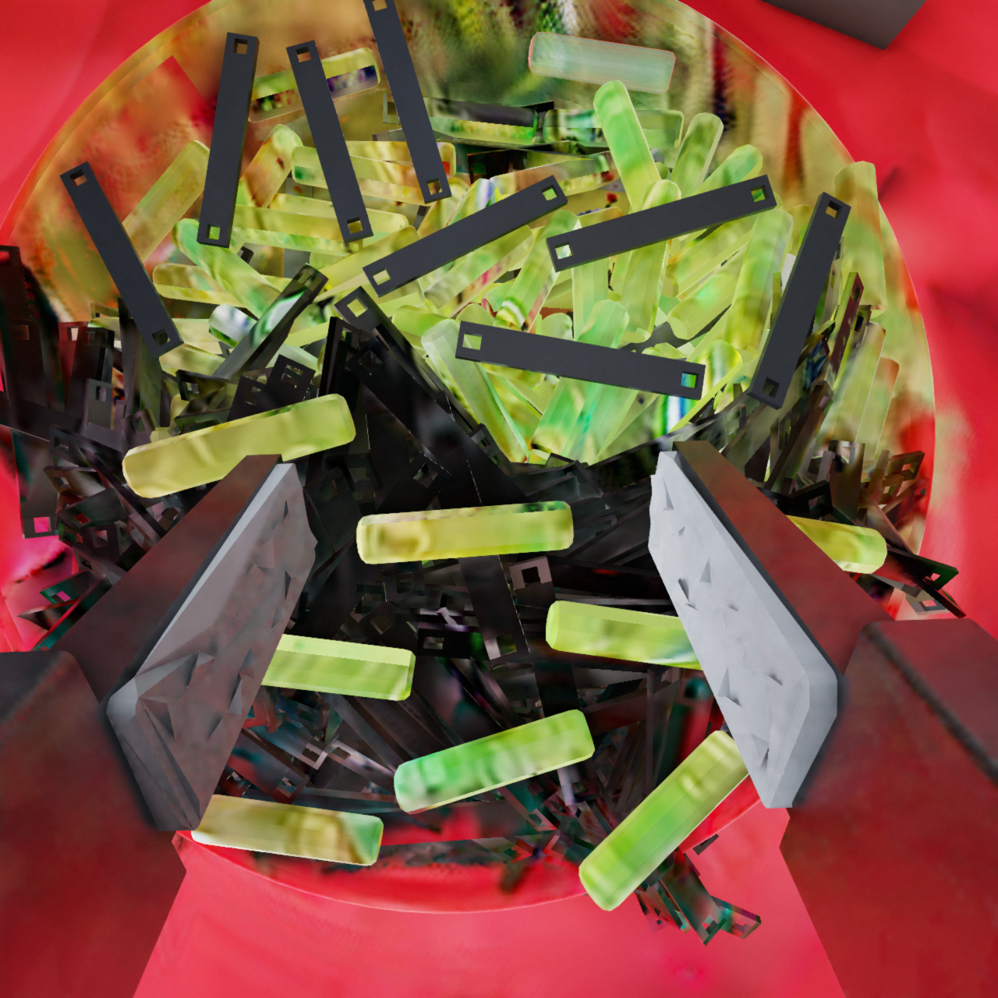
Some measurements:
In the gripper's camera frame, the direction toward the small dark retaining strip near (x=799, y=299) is up.
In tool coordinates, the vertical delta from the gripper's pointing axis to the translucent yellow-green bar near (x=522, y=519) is 1.4 centimetres down.
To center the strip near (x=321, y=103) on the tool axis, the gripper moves 3.9 centimetres left and 5.4 centimetres up.
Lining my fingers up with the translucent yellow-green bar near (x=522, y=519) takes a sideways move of 0.7 centimetres right.
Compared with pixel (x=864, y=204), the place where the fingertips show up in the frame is lower.
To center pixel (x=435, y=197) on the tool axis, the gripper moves 1.2 centimetres left and 3.3 centimetres up.
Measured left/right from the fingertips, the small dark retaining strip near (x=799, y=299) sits 6.9 centimetres right.
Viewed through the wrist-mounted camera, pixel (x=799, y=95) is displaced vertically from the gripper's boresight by 5.6 centimetres up.
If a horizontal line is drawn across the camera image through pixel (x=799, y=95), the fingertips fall below it.
